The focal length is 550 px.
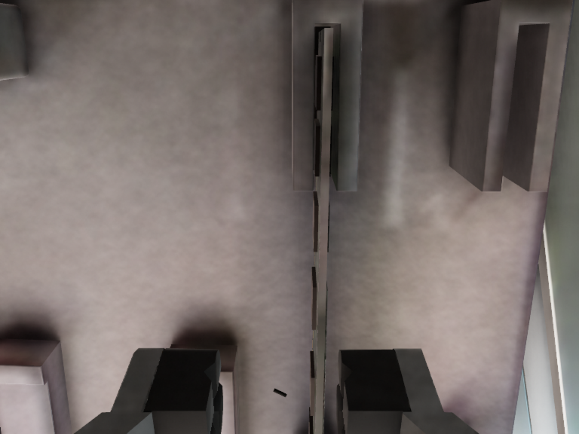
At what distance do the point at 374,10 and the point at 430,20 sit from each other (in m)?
0.012

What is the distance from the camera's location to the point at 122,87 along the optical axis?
126mm

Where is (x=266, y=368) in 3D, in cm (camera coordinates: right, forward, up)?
(-0.6, 14.7, -4.0)

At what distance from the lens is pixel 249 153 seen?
13.1 cm

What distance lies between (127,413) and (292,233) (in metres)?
0.064

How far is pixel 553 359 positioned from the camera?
0.505 feet

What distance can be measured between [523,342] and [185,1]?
0.385 feet

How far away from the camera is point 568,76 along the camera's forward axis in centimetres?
13.0

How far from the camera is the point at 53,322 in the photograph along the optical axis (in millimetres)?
144

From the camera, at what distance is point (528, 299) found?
0.459ft

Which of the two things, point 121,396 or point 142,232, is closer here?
point 121,396

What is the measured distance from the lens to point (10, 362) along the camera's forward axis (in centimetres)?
13.5

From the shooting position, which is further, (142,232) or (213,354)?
(142,232)

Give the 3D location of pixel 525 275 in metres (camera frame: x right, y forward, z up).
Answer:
(0.059, 0.138, -0.015)

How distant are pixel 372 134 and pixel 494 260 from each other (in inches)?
1.74

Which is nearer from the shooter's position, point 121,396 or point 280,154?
point 121,396

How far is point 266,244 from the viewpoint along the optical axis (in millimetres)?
137
